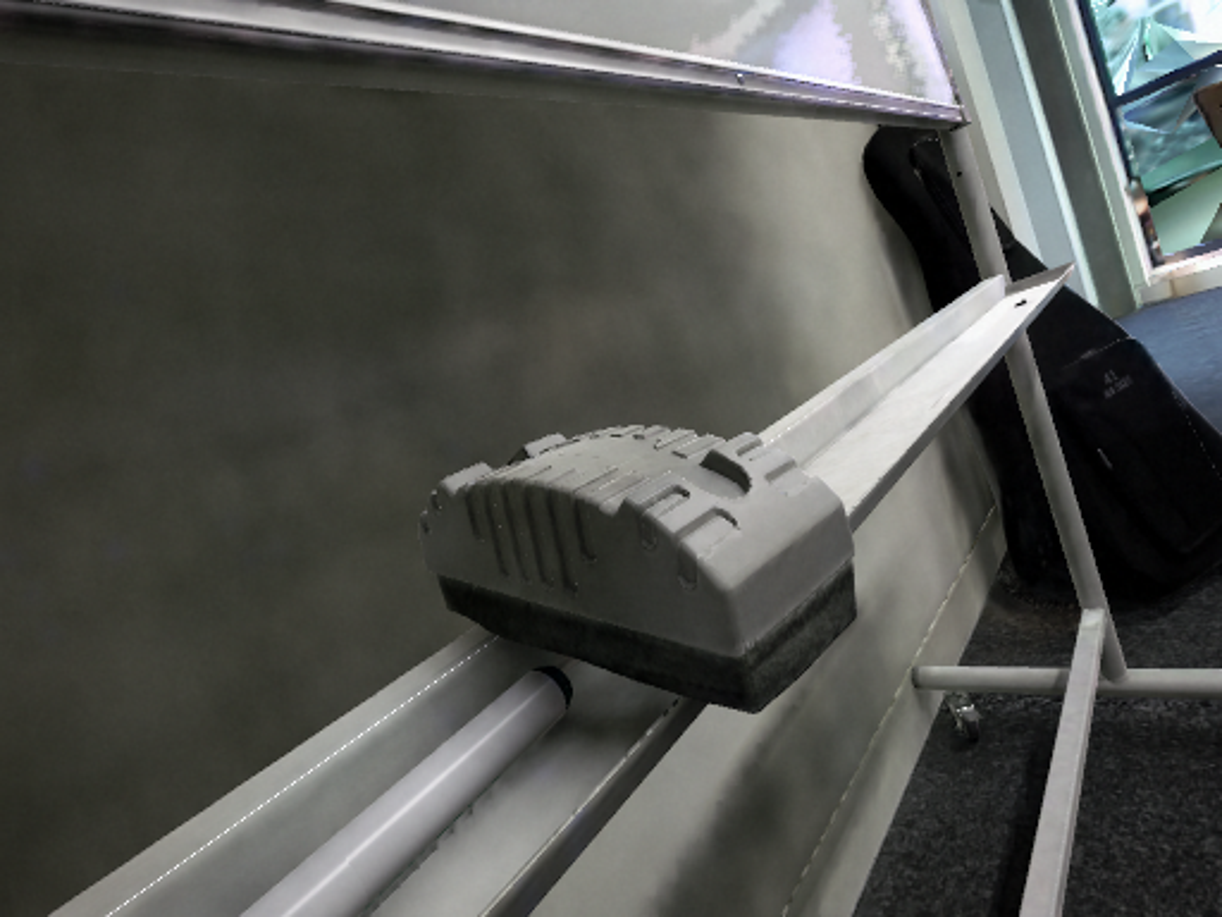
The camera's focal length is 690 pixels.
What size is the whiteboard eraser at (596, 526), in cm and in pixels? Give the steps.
Actual span ≈ 13.0 cm
Edge pixels: (444, 479), (856, 608)
Span in pixels = sqrt((856 - 444)^2 + (608 - 479)^2) = 432 px
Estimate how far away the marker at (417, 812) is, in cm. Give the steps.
Actual span ≈ 1.7 cm
Edge pixels: (395, 785), (439, 838)
Span in pixels = sqrt((439 - 395)^2 + (838 - 785)^2) = 69 px
Distance from the camera = focal length * actual span / span in pixels = 690 * 1.7 / 69 = 17.0 cm
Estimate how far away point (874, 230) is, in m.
1.47
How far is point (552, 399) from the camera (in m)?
0.69
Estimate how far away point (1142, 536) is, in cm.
122.3
